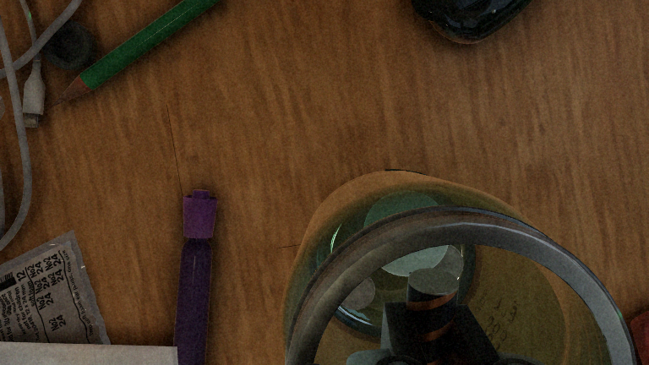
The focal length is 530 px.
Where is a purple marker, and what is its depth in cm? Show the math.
Position in the image: (191, 310)
Edges: (176, 300), (209, 302)
Apparent size = √((209 - 176)² + (302 - 300)²) = 33 px
Actual size ≈ 1.7 cm
Distance = focal length · actual size / apparent size = 530 · 1.7 / 33 = 27.3 cm
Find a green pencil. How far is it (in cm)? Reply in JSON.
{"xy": [85, 77], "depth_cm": 28.2}
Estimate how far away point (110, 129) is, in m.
0.295
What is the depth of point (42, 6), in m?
0.291
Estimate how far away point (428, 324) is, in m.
0.147
